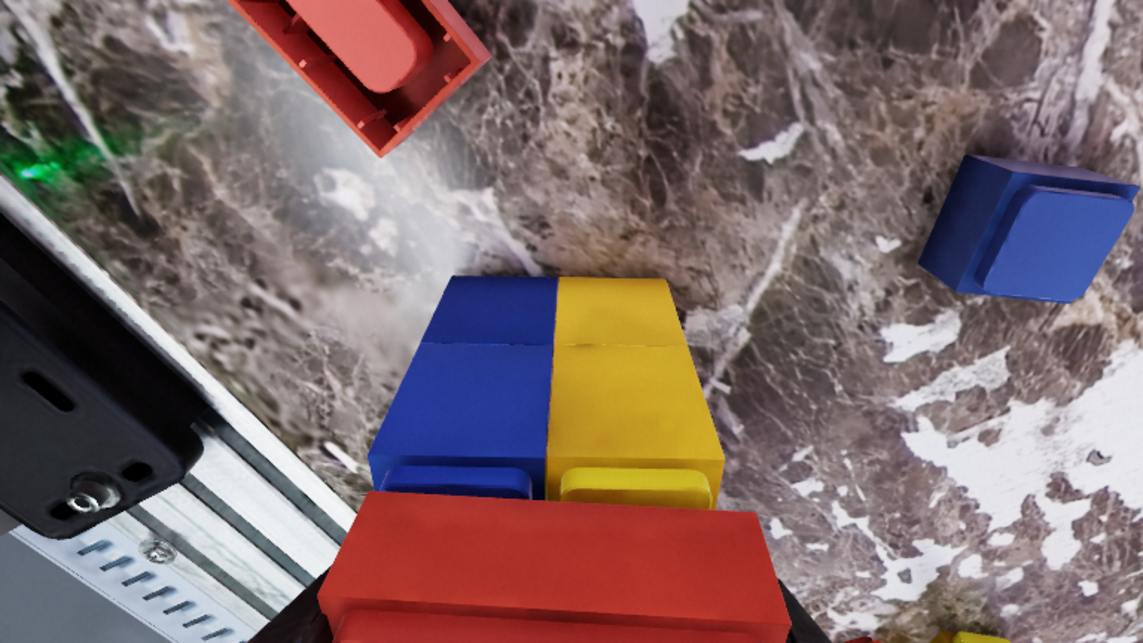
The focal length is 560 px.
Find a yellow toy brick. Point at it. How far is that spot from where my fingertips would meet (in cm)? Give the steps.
Where the fingertips would meet: pixel (556, 598), depth ≈ 9.5 cm
Yellow toy brick: pixel (588, 304), depth ≈ 15.2 cm
Forward = object depth - fingertip depth = 15.2 - 9.5 = 5.7 cm
Right of the fingertips ≈ 0.7 cm
Down from the fingertips ≈ -5.1 cm
Distance = sqrt(forward^2 + right^2 + down^2) = sqrt(5.7^2 + 0.7^2 + (-5.1)^2) = 7.7 cm
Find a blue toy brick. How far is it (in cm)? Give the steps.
Pixel: (983, 213)
Edge pixels: (1020, 299), (1036, 162)
Span in the image = sqrt((1036 - 1020)^2 + (299 - 162)^2) = 138 px
Real span ≈ 3.6 cm
Distance from the camera = focal length * real span / span in the image = 560 * 3.6 / 138 = 14.6 cm
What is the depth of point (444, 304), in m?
0.151
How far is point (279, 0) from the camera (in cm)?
12.9
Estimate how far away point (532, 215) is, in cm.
15.9
